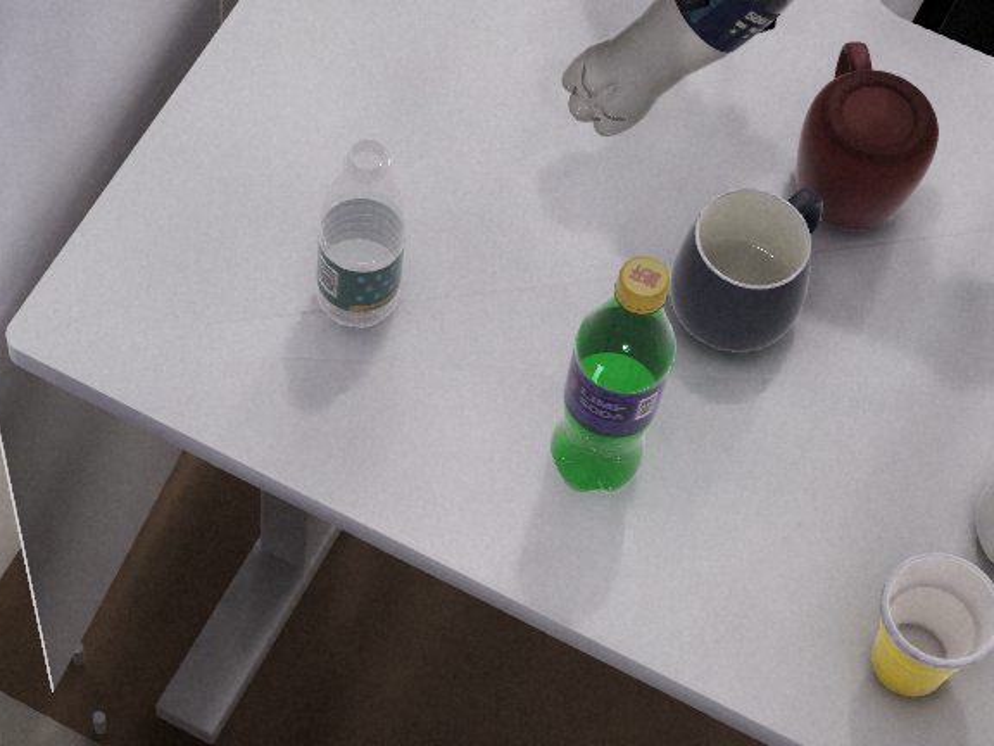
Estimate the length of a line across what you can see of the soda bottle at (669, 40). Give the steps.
True size ≈ 5.4 cm
Opposite edges: (645, 8), (693, 72)
Size in the image = √((693 − 645)² + (72 − 8)²) = 80 px
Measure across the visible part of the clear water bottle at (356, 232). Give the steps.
True size ≈ 5.7 cm
Opposite edges: (319, 230), (405, 235)
Size in the image = √((405 − 319)² + (235 − 230)²) = 86 px
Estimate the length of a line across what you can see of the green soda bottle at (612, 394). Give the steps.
True size ≈ 6.2 cm
Opposite edges: (564, 382), (659, 406)
Size in the image = √((659 − 564)² + (406 − 382)²) = 98 px
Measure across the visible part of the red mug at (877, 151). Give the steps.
True size ≈ 9.1 cm
Opposite edges: (807, 112), (923, 177)
Size in the image = √((923 − 807)² + (177 − 112)²) = 133 px
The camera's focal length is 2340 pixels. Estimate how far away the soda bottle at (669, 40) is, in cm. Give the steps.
Distance = focal length × true size ÷ size in the image = 2340 × 5.4 ÷ 80 = 157.9 cm
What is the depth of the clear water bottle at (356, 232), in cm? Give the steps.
Distance = focal length × true size ÷ size in the image = 2340 × 5.7 ÷ 86 = 155.1 cm
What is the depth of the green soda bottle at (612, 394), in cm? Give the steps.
Distance = focal length × true size ÷ size in the image = 2340 × 6.2 ÷ 98 = 148.0 cm
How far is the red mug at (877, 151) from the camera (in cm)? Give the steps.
Distance = focal length × true size ÷ size in the image = 2340 × 9.1 ÷ 133 = 160.1 cm
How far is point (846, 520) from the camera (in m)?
1.56
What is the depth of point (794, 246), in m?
1.61
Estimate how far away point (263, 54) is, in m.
1.74
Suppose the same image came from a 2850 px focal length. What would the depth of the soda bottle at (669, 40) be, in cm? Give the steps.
Distance = focal length × true size ÷ size in the image = 2850 × 5.4 ÷ 80 = 192.4 cm
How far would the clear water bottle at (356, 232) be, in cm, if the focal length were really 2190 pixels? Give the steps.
Distance = focal length × true size ÷ size in the image = 2190 × 5.7 ÷ 86 = 145.2 cm
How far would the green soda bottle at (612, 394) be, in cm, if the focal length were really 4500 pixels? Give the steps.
Distance = focal length × true size ÷ size in the image = 4500 × 6.2 ÷ 98 = 284.7 cm
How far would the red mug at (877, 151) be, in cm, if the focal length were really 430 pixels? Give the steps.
Distance = focal length × true size ÷ size in the image = 430 × 9.1 ÷ 133 = 29.4 cm
